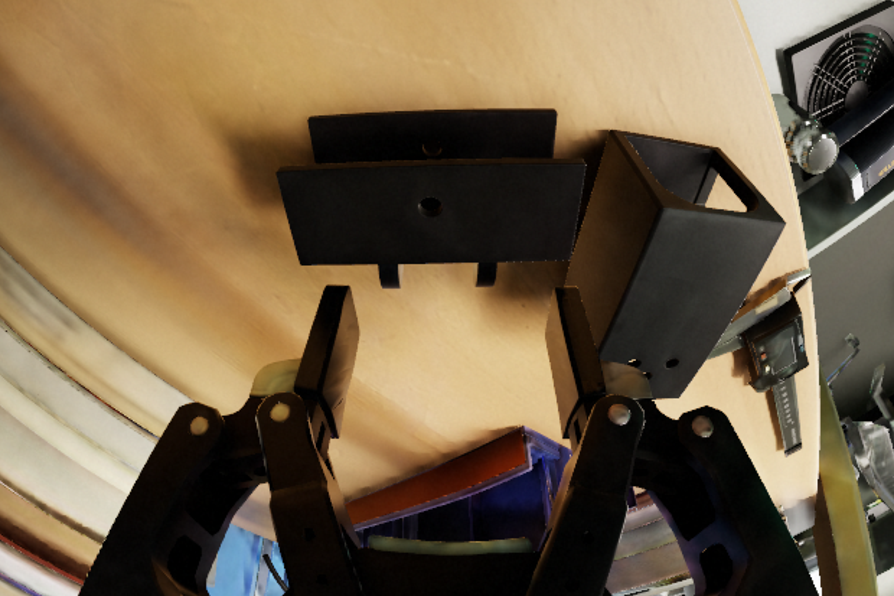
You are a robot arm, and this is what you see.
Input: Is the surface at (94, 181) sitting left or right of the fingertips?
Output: Left.
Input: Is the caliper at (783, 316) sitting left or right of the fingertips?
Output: Right.
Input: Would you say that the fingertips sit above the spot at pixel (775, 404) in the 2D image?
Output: Yes.
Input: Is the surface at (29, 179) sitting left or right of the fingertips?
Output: Left.
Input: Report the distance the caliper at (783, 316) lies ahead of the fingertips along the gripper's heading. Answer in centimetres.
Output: 2.7 centimetres.
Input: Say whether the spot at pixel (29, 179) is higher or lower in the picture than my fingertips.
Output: Higher.
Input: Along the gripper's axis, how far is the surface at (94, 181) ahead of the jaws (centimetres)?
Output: 3.2 centimetres.
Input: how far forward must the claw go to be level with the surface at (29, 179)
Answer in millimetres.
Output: 31 millimetres.
